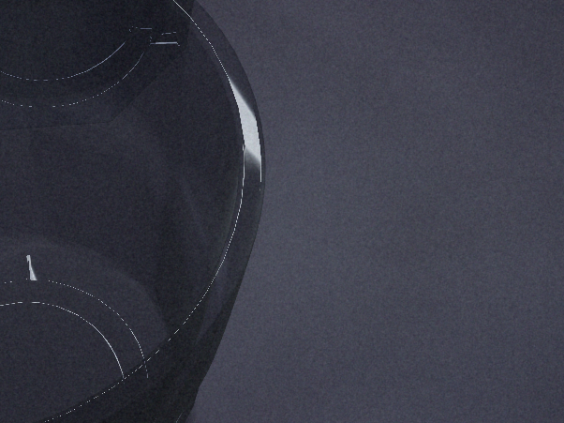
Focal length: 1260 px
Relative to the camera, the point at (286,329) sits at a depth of 0.25 metres.
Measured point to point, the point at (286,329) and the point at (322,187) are 0.03 metres apart.
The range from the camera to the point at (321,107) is 0.28 metres.
